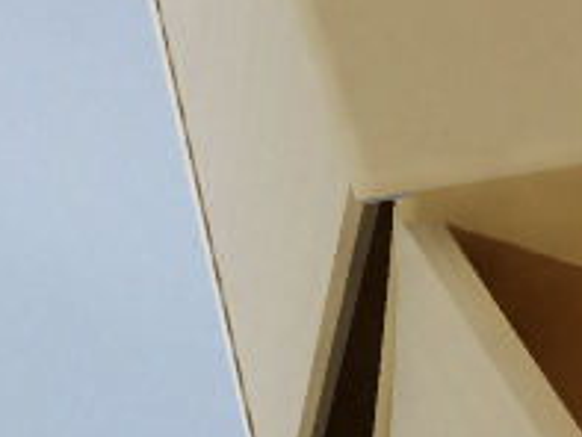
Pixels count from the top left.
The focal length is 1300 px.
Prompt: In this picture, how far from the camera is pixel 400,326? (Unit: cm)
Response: About 9.1 centimeters

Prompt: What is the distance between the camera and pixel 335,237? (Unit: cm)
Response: About 8.7 centimeters

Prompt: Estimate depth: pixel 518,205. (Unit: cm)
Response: About 8.4 centimeters

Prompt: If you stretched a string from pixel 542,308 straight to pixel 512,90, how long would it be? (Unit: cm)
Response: About 1.8 centimeters

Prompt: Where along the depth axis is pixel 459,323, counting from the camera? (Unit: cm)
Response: About 8.0 centimeters

